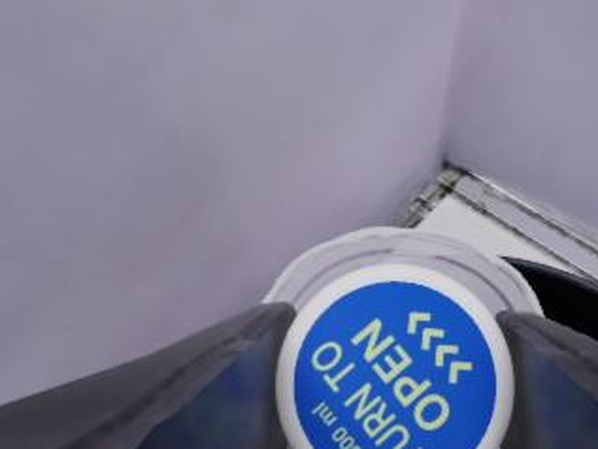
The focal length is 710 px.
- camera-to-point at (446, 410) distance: 0.09 metres
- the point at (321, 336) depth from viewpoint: 0.09 metres
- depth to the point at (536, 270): 0.32 metres
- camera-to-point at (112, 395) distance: 0.06 metres
